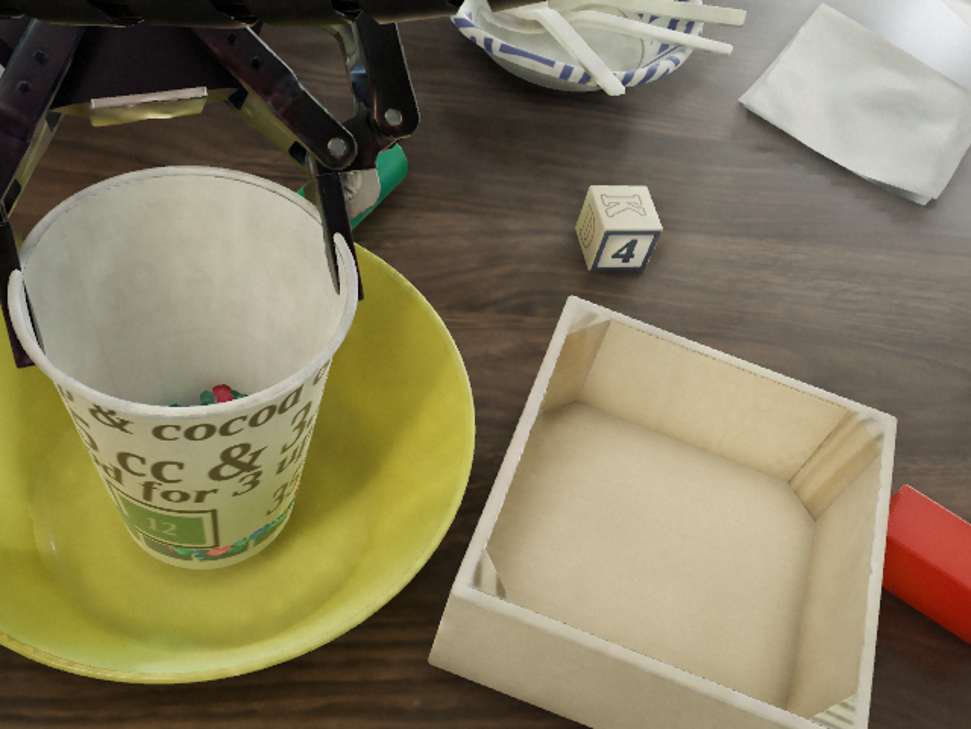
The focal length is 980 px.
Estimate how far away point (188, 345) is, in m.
0.333
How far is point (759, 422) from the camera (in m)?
0.389
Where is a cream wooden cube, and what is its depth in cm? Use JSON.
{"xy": [609, 228], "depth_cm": 44.5}
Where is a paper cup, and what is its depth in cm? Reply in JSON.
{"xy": [170, 312], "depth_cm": 32.0}
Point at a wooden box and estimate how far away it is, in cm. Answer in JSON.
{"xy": [718, 567], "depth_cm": 38.3}
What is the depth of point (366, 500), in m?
0.368
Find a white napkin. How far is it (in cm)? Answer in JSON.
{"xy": [835, 97], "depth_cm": 57.1}
